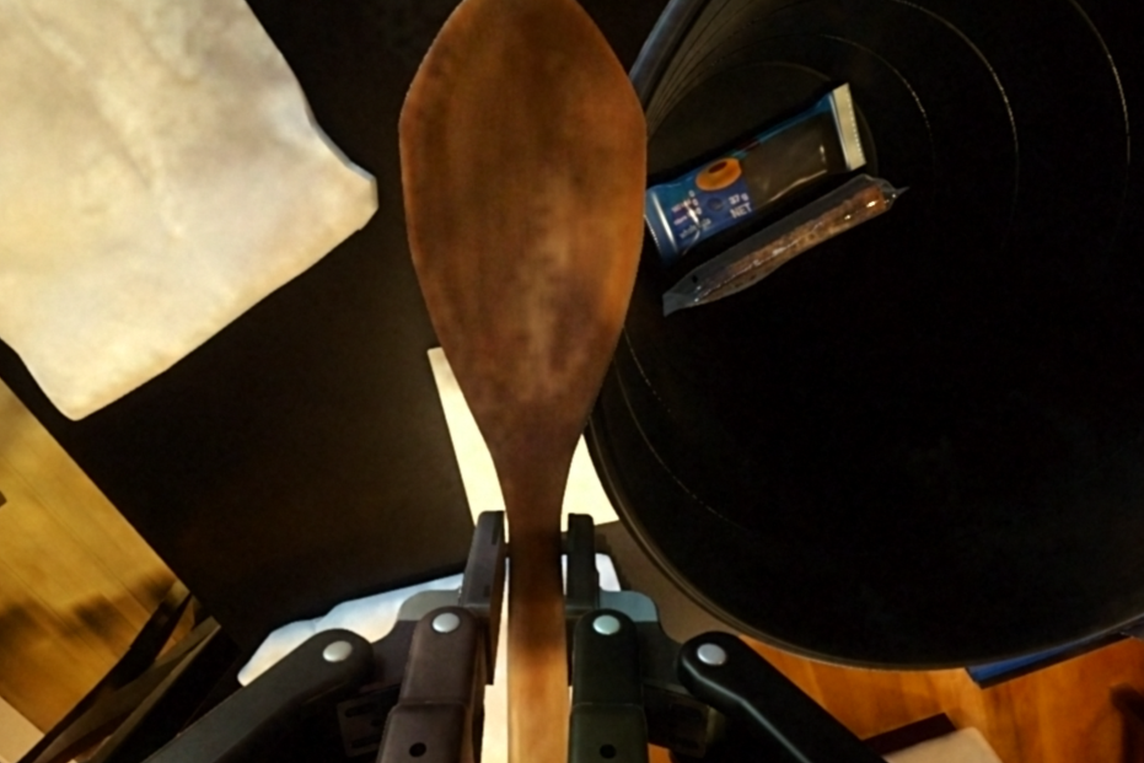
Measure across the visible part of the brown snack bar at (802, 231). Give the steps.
Actual size ≈ 15.2 cm
Endpoints: (663, 309), (889, 183)
Size in pixels = √((889 − 663)² + (309 − 183)²) = 259 px
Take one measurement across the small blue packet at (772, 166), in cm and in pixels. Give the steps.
Actual size ≈ 13.9 cm
Endpoints: (648, 232), (856, 123)
Size in pixels = √((856 − 648)² + (232 − 123)²) = 235 px
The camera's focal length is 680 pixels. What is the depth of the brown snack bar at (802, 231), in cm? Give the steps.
Depth = focal length × actual size ÷ size in pixels = 680 × 15.2 ÷ 259 = 39.9 cm
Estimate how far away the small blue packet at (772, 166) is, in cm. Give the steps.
Depth = focal length × actual size ÷ size in pixels = 680 × 13.9 ÷ 235 = 40.2 cm
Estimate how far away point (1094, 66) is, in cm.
27.6
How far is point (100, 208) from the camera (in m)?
0.400
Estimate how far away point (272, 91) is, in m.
0.381
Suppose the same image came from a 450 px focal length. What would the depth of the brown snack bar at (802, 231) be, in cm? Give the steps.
Depth = focal length × actual size ÷ size in pixels = 450 × 15.2 ÷ 259 = 26.4 cm
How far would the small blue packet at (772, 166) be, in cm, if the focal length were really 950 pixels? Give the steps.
Depth = focal length × actual size ÷ size in pixels = 950 × 13.9 ÷ 235 = 56.2 cm
